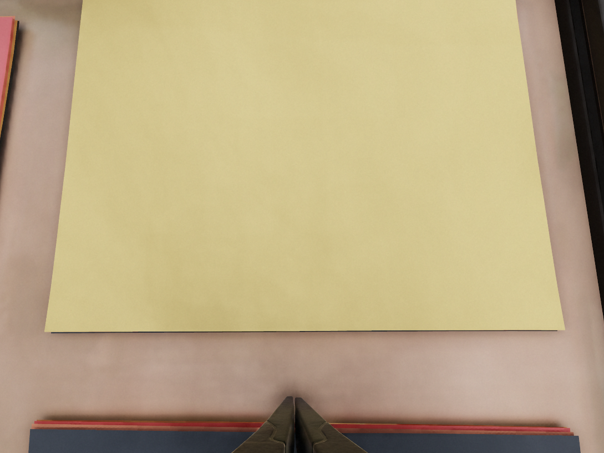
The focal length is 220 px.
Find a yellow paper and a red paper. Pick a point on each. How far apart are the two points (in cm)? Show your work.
Yellow paper: pixel (235, 212), depth ~ 13.6 cm
Red paper: pixel (399, 427), depth ~ 12.2 cm
Gap in the image plane ~ 15.5 cm
Depth gap = 13.6 - 12.2 = 1.4 cm
Straight-line distance = sqrt(gap in the image plane**2 + depth gap**2) = sqrt(15.5**2 + 1.4**2) = 15.6 cm
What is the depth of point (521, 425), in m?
0.124
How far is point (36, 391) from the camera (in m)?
0.131
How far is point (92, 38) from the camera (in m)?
0.152
